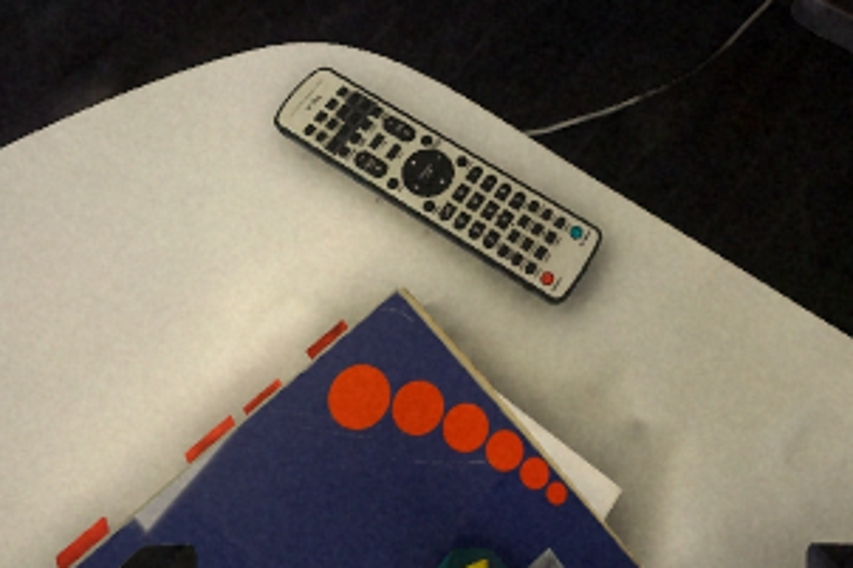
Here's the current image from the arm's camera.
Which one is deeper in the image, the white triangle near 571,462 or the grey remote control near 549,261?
My answer is the grey remote control.

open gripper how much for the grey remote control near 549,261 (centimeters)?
Something like 5.1 centimeters.

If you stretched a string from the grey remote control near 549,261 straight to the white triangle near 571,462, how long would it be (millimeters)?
Straight line: 101 millimeters.

